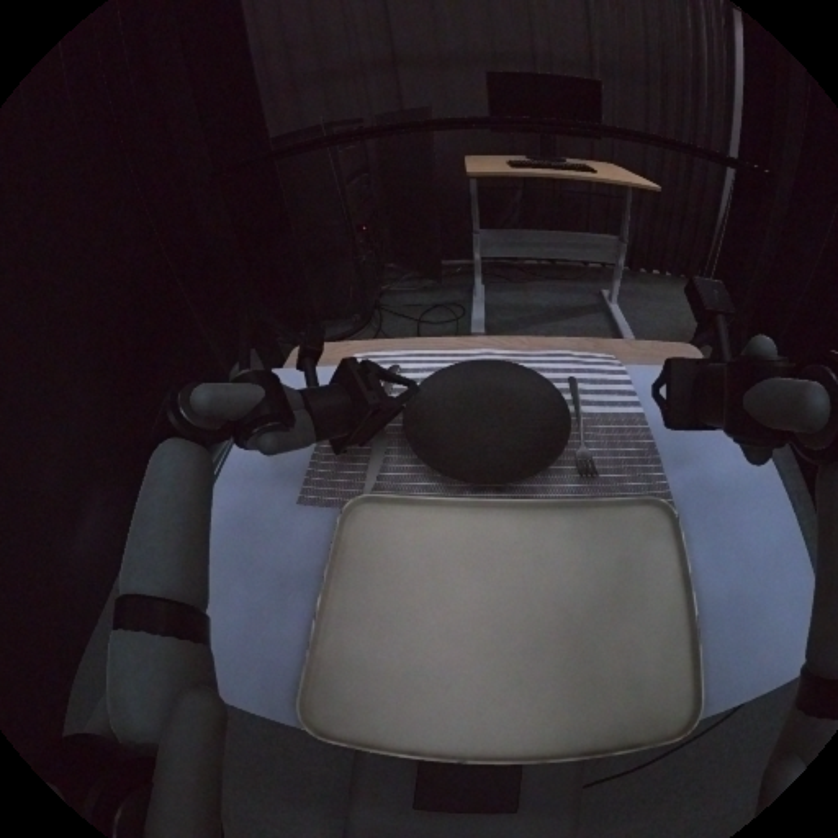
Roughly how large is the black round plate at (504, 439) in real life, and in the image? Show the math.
Real size: about 20.8 cm
Opposite edges: (402, 423), (571, 423)
Apparent size = 571 - 402 = 169 px
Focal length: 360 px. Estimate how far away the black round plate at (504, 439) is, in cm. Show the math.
Distance = focal length * real size / apparent size = 360 * 20.8 / 169 = 44.3 cm
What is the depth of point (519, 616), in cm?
29.1
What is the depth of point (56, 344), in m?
0.721
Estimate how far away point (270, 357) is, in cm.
152.0
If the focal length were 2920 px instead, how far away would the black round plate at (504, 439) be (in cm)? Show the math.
Distance = focal length * real size / apparent size = 2920 * 20.8 / 169 = 359.4 cm
